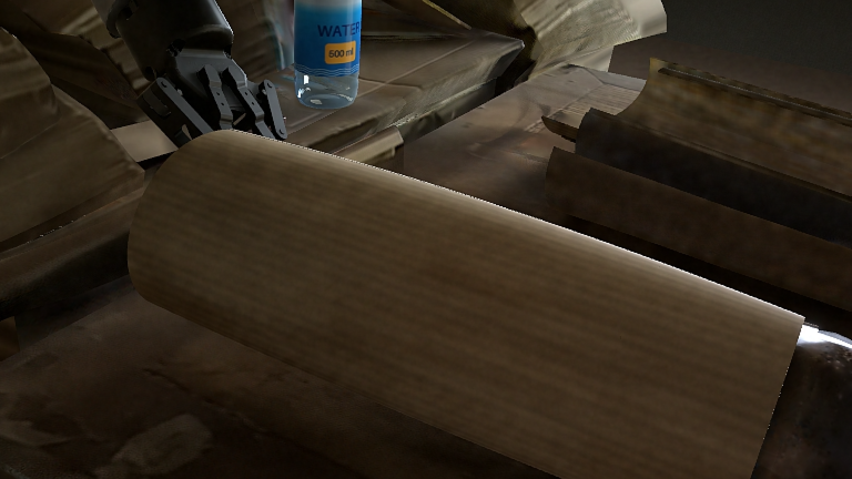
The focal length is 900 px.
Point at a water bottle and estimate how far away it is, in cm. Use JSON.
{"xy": [331, 80], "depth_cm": 86.5}
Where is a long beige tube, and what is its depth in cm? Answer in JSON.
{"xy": [462, 288], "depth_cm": 48.4}
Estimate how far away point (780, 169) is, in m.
0.911
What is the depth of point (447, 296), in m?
0.485
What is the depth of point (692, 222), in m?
0.727
